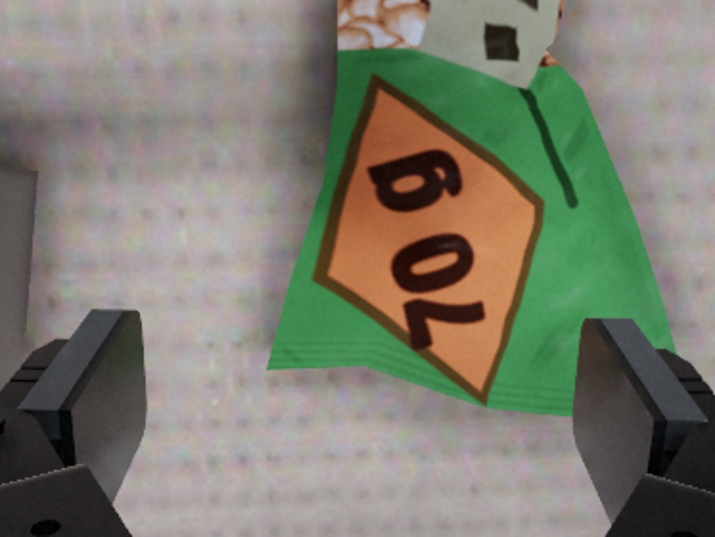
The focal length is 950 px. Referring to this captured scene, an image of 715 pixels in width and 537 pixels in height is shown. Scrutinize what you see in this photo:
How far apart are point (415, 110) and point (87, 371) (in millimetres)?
110

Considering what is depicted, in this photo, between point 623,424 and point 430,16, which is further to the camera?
point 430,16

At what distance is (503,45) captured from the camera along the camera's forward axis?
0.684ft

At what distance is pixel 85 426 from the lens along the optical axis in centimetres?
12.0

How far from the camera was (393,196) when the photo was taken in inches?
8.34

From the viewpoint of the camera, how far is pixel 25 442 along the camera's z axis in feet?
0.343

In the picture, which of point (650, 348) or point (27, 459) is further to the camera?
point (650, 348)

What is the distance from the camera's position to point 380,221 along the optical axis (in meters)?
0.213

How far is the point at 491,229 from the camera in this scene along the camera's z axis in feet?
0.689

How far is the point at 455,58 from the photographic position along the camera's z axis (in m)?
0.208

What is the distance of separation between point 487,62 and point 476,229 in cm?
3.6

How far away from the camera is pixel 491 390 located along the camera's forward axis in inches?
9.09

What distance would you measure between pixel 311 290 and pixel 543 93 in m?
0.071

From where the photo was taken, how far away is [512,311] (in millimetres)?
220

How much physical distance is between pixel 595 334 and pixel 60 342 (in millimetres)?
80

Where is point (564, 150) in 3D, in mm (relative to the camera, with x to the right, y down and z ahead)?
(47, -27, 217)

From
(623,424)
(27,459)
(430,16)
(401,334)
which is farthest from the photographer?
(401,334)

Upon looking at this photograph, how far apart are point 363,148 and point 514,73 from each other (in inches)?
1.47

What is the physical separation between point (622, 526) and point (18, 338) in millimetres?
192

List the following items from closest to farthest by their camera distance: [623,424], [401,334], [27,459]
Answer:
[27,459] < [623,424] < [401,334]

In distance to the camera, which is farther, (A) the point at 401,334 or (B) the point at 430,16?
(A) the point at 401,334

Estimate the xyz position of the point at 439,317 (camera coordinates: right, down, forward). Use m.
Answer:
(0.019, 0.011, 0.219)

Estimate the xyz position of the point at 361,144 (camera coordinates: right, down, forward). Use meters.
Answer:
(0.001, -0.028, 0.215)
